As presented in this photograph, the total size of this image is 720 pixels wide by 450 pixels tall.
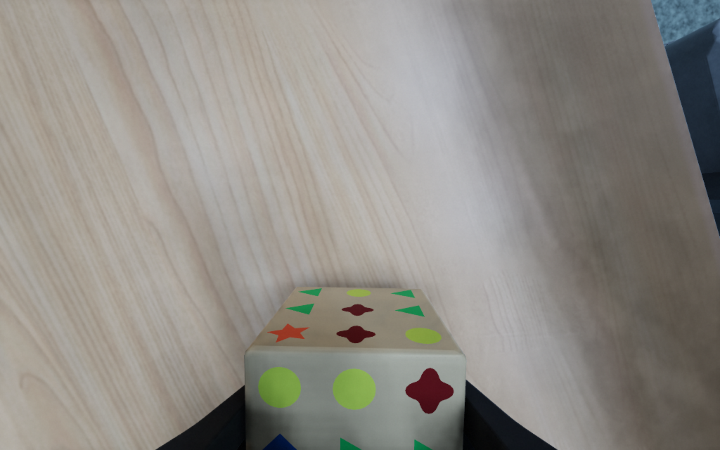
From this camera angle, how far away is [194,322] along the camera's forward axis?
0.150 metres

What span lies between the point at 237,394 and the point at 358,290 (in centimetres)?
5.7

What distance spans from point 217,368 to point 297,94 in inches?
5.54

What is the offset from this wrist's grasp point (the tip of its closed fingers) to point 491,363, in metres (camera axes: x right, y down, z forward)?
(0.067, 0.016, 0.049)

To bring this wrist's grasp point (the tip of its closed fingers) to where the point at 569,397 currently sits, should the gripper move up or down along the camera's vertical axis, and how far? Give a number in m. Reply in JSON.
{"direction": "down", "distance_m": 0.034}

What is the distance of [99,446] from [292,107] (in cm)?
20.0

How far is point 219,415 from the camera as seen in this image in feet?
0.235

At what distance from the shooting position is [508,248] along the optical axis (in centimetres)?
14.6

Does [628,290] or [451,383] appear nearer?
[451,383]

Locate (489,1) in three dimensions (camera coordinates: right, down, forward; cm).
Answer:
(5.9, -10.2, 13.6)

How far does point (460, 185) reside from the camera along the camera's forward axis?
5.65 inches

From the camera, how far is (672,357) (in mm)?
149

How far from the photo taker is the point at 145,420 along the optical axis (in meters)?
0.155

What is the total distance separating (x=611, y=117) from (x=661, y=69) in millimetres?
30

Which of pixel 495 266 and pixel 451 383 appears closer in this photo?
pixel 451 383

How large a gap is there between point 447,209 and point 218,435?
0.394 feet

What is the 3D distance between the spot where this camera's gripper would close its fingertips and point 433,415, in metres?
0.034

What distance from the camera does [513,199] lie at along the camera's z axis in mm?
144

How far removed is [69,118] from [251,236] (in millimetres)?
102

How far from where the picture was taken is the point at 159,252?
0.148 metres

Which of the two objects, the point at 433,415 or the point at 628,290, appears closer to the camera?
the point at 433,415

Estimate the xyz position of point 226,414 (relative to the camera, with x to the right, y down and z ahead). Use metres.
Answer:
(-0.032, 0.045, 0.072)

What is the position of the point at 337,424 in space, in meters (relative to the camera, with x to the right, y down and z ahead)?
(-0.006, 0.050, 0.076)

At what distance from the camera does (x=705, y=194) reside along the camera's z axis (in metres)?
0.142

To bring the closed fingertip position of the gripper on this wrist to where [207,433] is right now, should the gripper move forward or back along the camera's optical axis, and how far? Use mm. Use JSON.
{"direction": "back", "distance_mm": 37}
